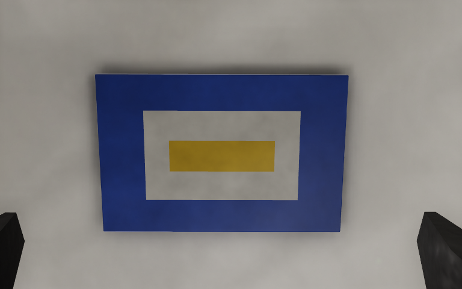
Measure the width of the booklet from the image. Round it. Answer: 0.05 m
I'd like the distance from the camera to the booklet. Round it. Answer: 0.13 m
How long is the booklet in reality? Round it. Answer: 0.07 m
